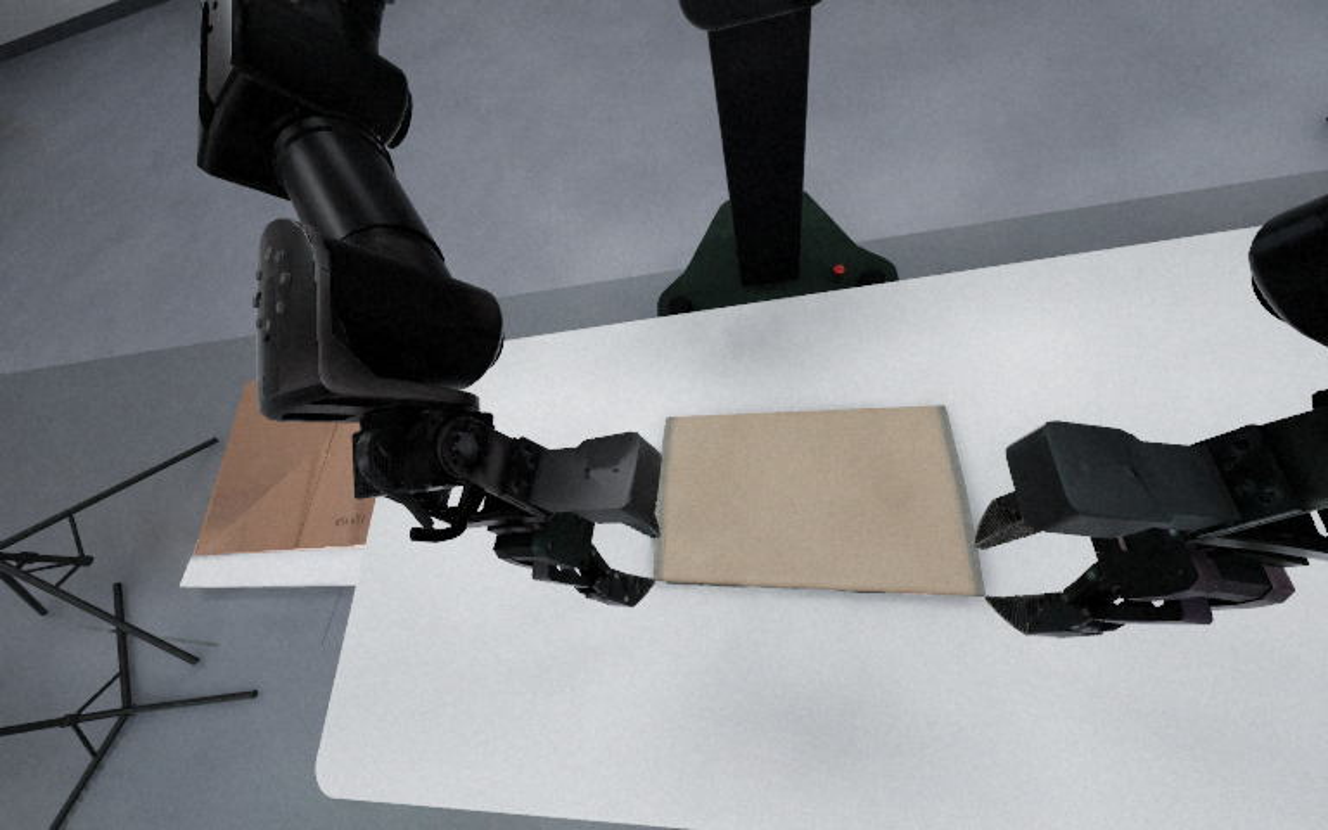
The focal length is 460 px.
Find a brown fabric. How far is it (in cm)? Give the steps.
Location: (825, 514)
Edge pixels: (819, 410), (819, 589)
Span in pixels = 589 - 410 = 179 px
Physical span ~ 20.7 cm
Distance = focal length * physical span / span in pixels = 460 * 20.7 / 179 = 53.2 cm
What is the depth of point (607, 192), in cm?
192.7
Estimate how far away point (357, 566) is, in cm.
144.6
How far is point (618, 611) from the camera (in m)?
0.55
